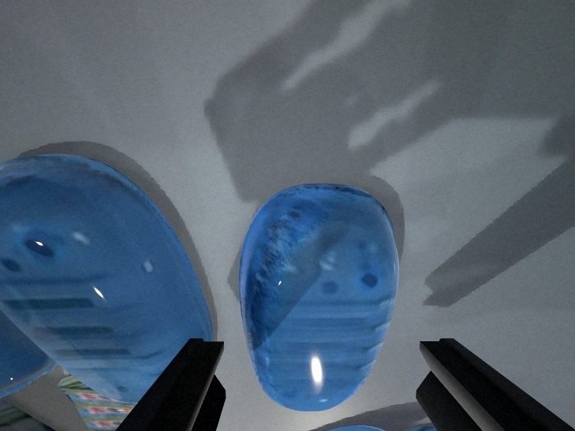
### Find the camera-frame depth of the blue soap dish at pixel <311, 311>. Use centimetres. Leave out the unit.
5.2

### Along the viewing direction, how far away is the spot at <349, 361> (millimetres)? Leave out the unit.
63

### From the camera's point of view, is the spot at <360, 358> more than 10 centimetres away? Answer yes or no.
no

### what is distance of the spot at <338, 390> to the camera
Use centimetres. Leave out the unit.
7.2

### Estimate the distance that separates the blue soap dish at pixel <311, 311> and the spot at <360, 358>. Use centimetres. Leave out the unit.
3.0

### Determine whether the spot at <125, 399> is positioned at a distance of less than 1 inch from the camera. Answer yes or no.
no

